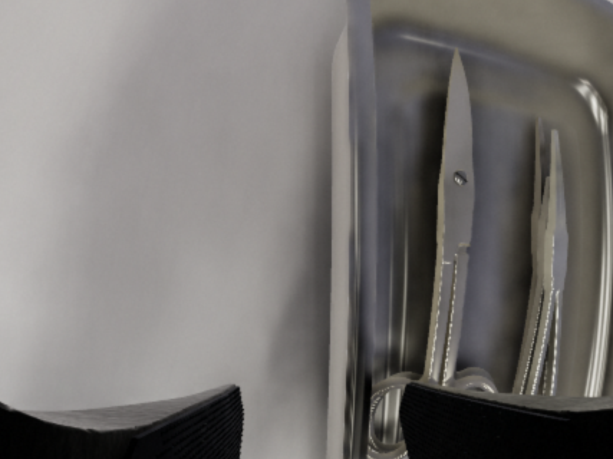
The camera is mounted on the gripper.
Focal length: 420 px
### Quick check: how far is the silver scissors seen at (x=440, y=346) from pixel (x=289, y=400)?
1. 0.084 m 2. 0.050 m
2. 0.050 m

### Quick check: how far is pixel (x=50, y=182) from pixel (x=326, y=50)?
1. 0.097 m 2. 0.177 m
1. 0.097 m

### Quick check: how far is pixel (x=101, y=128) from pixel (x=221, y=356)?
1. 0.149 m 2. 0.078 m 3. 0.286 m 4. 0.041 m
2. 0.078 m

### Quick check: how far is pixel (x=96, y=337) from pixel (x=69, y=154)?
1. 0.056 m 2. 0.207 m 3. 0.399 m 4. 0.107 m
1. 0.056 m

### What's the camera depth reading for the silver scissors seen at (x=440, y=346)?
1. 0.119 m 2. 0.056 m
1. 0.119 m

